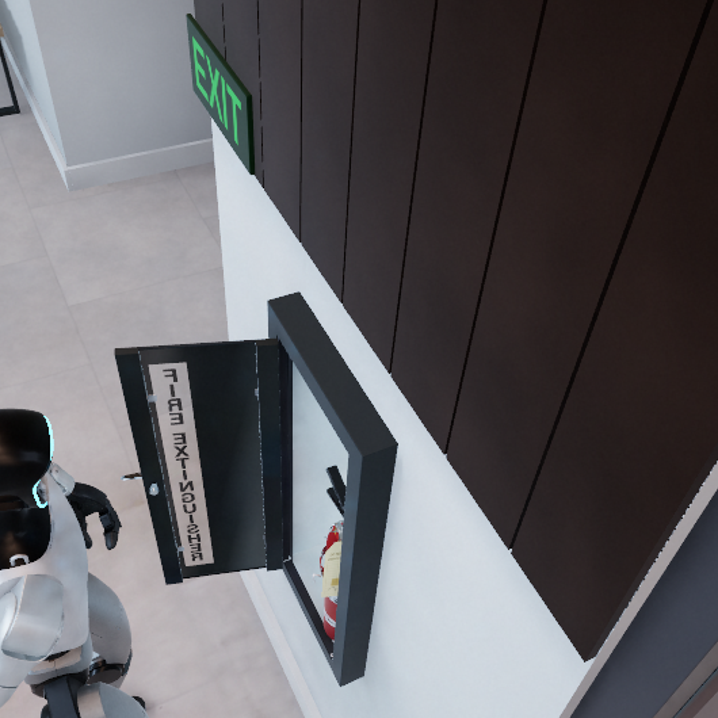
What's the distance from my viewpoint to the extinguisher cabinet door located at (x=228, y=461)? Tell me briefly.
1.36 m from the camera.
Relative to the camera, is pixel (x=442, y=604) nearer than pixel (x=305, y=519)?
Yep
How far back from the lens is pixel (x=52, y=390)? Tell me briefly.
Estimated at 2.79 m.
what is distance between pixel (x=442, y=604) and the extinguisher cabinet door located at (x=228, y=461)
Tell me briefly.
Close to 0.47 m.
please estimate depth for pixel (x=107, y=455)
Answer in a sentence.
I'd say 2.62 m.
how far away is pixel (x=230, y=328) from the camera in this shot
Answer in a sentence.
It's roughly 1.66 m from the lens.
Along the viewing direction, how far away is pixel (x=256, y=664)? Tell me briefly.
2.19 m.
